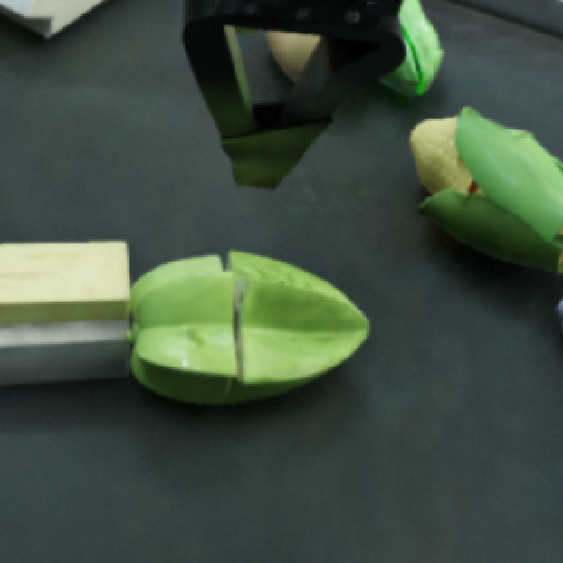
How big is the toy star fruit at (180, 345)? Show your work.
Physical span ≈ 4.5 cm
Edges: (177, 261), (183, 401)
Span in the image = √((183 − 177)² + (401 − 261)²) = 140 px
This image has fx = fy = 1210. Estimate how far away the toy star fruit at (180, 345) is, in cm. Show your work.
Distance from the camera = focal length × physical span ÷ span in the image = 1210 × 4.5 ÷ 140 = 38.9 cm
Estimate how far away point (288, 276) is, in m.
0.40
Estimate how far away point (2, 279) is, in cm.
37.7
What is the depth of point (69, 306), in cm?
37.7
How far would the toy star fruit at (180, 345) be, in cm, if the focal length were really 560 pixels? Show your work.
Distance from the camera = focal length × physical span ÷ span in the image = 560 × 4.5 ÷ 140 = 18.0 cm
